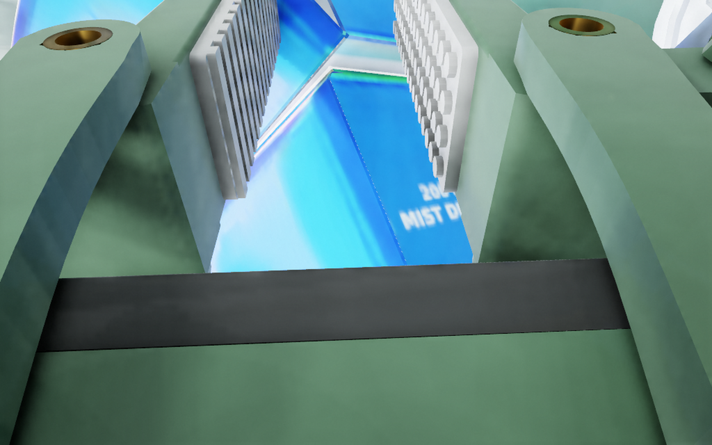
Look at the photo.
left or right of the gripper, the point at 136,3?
left
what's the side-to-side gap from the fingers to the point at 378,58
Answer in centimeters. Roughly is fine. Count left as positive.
-1
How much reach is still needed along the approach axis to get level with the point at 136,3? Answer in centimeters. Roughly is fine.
2
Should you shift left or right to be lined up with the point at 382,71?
right
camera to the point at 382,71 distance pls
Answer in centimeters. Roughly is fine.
14
